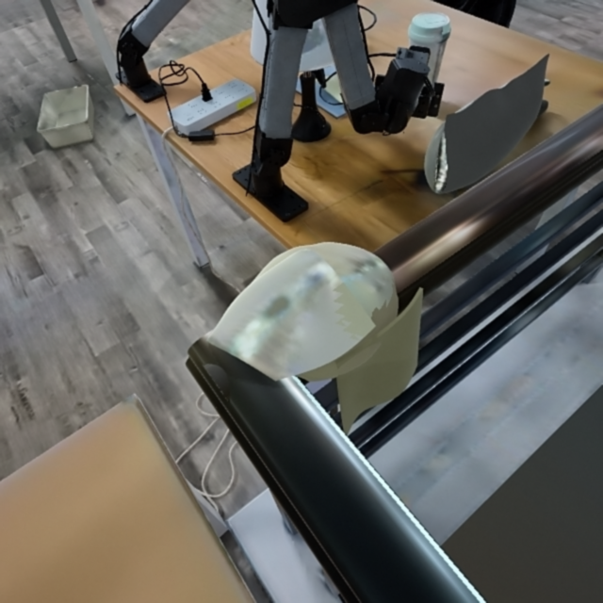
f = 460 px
the cream cloth near (367, 347) z-depth (centimeters) = 48.0
the off-white open container near (58, 128) z-depth (centimeters) = 237.3
the grey bag near (481, 122) z-depth (centimeters) = 83.9
the white power strip near (188, 116) z-depth (centimeters) = 113.5
the surface at (165, 20) z-depth (centimeters) = 114.0
the surface at (215, 473) z-depth (centimeters) = 139.8
sensor-to-surface at (161, 73) distance (centimeters) = 133.7
depth to the surface at (8, 564) (centimeters) = 62.1
